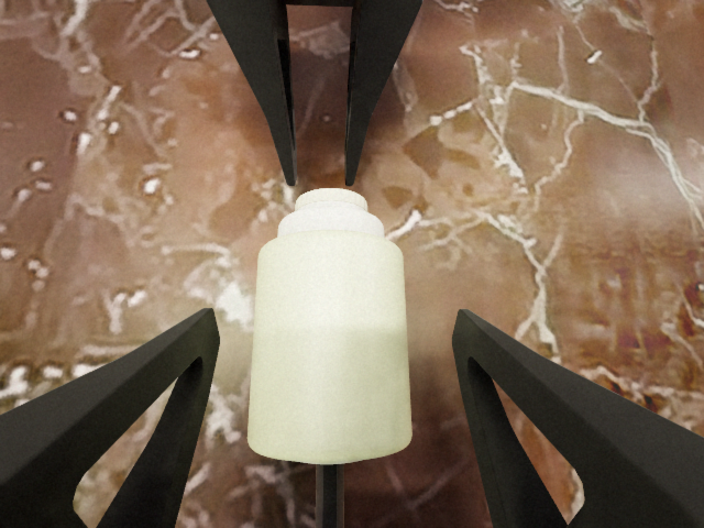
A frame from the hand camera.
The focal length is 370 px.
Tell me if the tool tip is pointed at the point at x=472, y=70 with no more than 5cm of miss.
no
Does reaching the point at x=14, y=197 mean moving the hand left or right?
left
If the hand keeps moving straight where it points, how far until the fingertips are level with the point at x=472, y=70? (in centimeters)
about 15.8cm
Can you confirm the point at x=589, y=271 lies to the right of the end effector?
yes
